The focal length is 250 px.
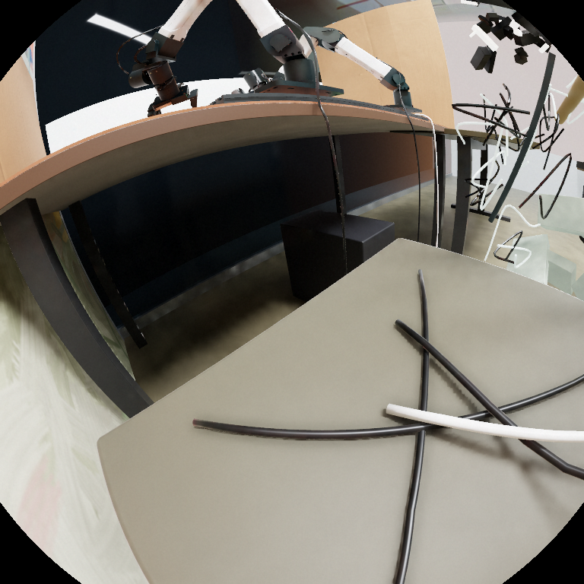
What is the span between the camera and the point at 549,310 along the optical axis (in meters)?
0.170

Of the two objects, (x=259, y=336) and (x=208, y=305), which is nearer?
(x=259, y=336)

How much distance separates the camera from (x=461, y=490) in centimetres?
8.4

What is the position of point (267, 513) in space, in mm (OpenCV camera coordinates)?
(-14, 123, 98)

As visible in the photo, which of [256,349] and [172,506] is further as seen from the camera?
[256,349]

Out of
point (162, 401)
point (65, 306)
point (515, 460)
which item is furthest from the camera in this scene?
point (65, 306)

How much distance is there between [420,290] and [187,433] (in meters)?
0.258

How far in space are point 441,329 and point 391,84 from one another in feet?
2.733

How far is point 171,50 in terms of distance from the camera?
354mm

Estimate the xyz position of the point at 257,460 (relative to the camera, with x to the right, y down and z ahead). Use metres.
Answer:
(-0.022, 0.105, 0.129)

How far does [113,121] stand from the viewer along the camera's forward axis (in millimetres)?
662

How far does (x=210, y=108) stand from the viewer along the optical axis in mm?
256

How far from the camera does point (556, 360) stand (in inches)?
4.88

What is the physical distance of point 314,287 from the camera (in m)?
1.013

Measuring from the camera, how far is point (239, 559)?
74mm

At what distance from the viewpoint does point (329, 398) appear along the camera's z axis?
161 mm

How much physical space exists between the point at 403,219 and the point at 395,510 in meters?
2.122

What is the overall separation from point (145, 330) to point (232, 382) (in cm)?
117.8

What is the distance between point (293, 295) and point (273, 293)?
115 millimetres

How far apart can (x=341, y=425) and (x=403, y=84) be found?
36.74 inches

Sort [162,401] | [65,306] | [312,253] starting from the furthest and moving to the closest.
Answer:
[312,253] > [65,306] > [162,401]

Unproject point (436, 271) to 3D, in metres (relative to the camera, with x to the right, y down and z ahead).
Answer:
(0.179, -0.025, 0.271)
